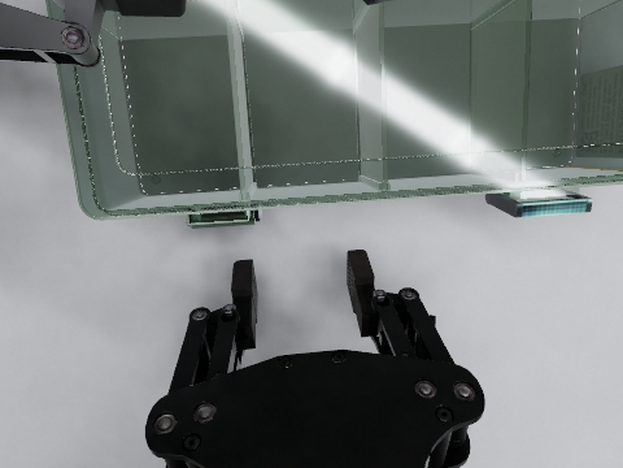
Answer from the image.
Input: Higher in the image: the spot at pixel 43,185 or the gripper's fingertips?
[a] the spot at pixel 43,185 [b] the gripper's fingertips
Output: a
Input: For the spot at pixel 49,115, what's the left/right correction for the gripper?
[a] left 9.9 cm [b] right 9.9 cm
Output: a
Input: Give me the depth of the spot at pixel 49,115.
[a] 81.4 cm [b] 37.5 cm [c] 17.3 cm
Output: c
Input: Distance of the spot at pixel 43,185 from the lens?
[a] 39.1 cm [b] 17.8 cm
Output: b
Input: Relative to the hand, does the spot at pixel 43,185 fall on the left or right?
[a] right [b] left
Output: b
